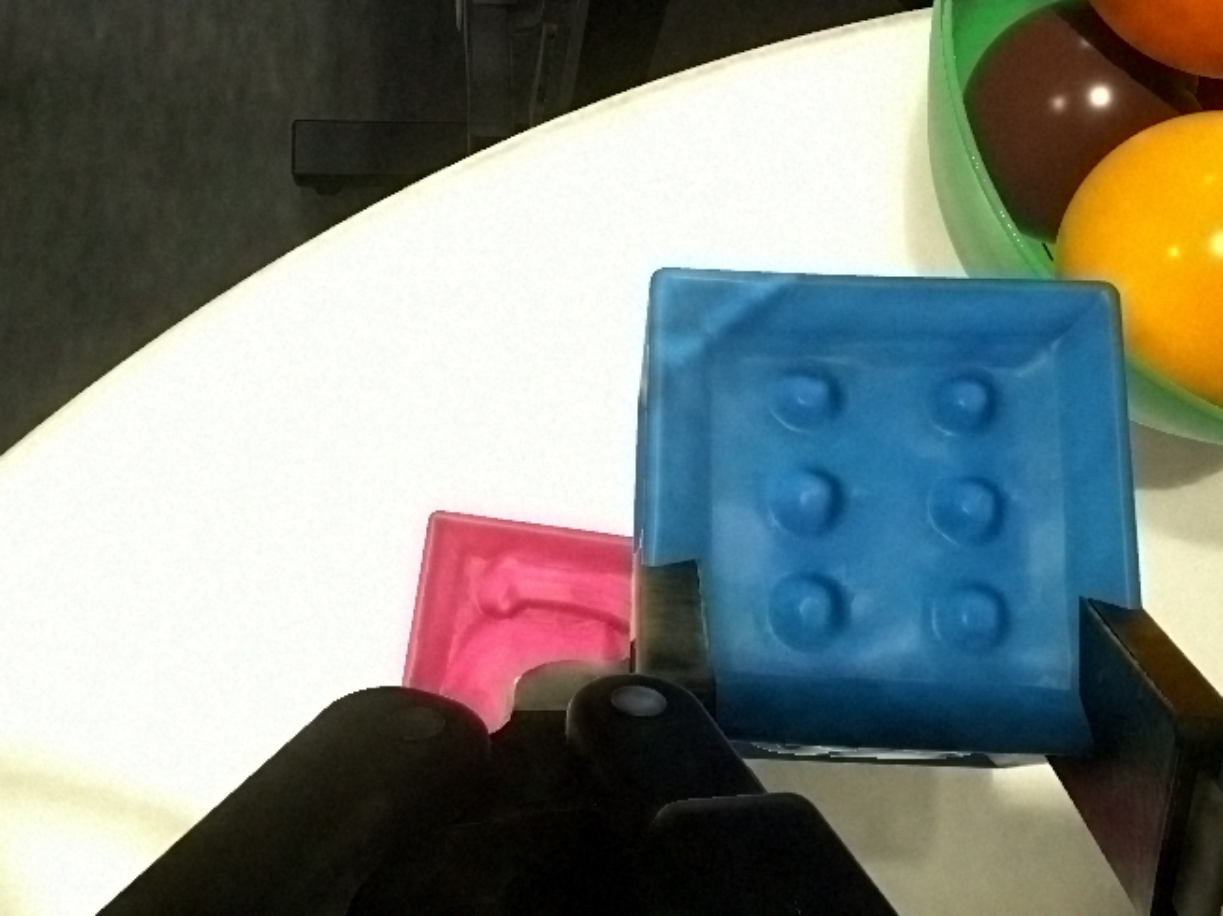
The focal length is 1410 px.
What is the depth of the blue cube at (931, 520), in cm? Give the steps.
Actual size ~ 5.6 cm
Edges: (634, 511), (1136, 527)
Size in pixels = sqrt((1136 - 634)**2 + (527 - 511)**2) = 502 px
Depth = focal length * actual size / size in pixels = 1410 * 5.6 / 502 = 15.7 cm
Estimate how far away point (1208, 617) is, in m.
0.314
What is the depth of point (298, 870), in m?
0.092
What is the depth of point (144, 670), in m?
0.289
